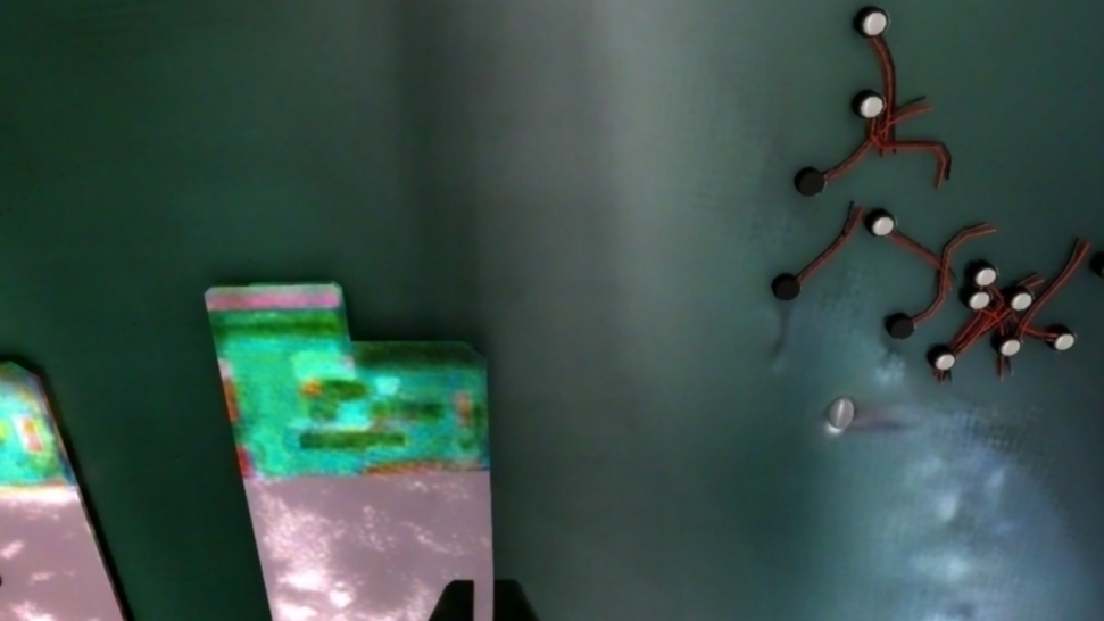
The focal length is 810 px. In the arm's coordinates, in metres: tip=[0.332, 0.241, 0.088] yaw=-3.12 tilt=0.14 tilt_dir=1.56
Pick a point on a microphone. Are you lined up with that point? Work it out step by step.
Microphone: at (870, 27)
Where the gripper would land: (485, 451)
Gap right in the picture ≈ 0.047 m
Gap up in the picture ≈ 0.068 m
Picture right, in the arm's axes = (cos(yaw), sin(yaw)) = (cos(-3.12), sin(-3.12)) = (-1.000, -0.022)
Picture up, in the arm's axes = (-sin(yaw), cos(yaw)) = (0.022, -1.000)
Move = gap right * picture right + gap up * picture up = 0.047 * (-1.000, -0.022) + 0.068 * (0.022, -1.000) = (-0.046, -0.069) m
Goal = tip + move = (0.332, 0.241) + (-0.046, -0.069) = (0.286, 0.172) m
Length of the move = sqrt((-0.046)^2 + (-0.069)^2) = 0.083 m
Lined up (within 0.02 m)? 0.083 >= 0.02, so no
